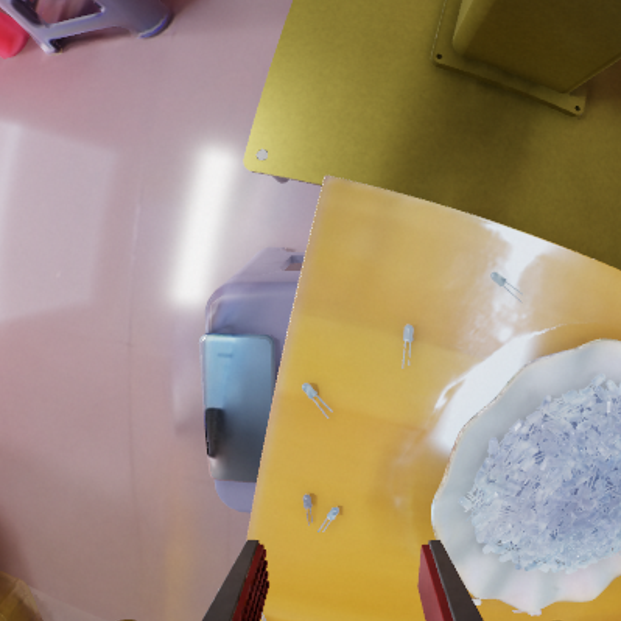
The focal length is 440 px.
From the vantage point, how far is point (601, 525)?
0.204 metres

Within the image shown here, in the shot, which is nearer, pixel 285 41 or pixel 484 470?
pixel 484 470

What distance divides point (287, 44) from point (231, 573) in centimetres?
48.1

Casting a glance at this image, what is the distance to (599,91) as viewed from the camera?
1.288ft

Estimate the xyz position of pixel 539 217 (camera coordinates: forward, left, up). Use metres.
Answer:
(0.422, -0.241, 0.107)

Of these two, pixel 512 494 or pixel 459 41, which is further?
pixel 459 41

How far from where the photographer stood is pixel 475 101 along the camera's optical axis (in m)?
0.413

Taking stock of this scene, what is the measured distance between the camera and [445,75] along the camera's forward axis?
0.412 metres

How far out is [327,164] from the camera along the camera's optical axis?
438 mm

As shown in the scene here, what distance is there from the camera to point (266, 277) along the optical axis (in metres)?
0.437

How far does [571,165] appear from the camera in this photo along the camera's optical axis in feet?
1.345

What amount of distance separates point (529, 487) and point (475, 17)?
38.2 cm

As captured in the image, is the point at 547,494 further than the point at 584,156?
No

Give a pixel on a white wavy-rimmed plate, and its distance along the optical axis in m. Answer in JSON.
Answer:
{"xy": [540, 374], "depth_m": 0.210}

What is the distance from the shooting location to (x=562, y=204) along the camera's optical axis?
41.7cm

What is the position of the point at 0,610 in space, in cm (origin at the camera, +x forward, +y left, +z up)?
(79.8, 88.7, -77.2)

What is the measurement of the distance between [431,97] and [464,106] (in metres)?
0.036
